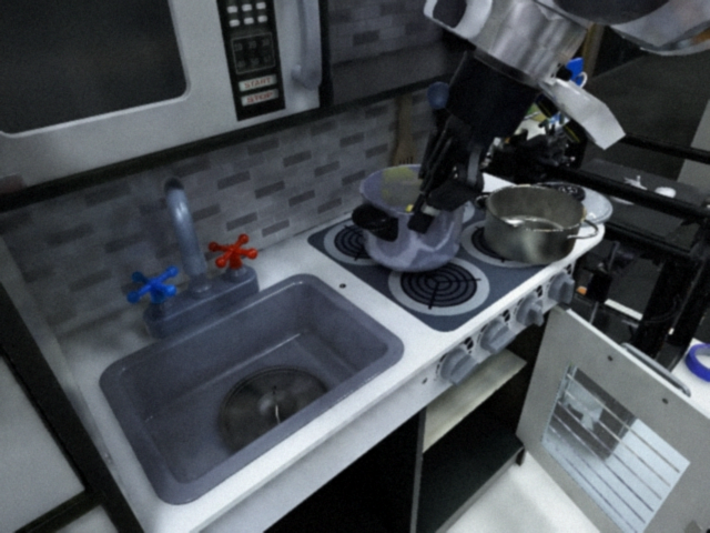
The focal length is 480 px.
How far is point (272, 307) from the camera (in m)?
0.57
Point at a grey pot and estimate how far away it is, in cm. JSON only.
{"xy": [398, 242], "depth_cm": 53.2}
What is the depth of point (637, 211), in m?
0.87
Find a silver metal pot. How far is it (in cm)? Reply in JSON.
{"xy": [547, 225], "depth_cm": 66.0}
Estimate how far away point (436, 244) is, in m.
0.54
